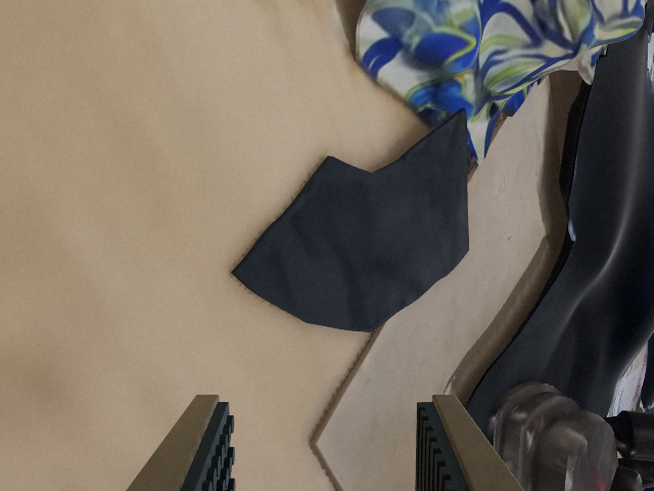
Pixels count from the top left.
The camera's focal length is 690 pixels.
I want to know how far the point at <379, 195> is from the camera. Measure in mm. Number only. 283
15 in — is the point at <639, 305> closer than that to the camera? No.
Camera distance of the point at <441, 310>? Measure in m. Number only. 0.353
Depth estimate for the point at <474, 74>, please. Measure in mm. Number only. 314
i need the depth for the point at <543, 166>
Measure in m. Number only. 0.457
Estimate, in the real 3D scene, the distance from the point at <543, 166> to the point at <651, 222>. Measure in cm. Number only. 22.9
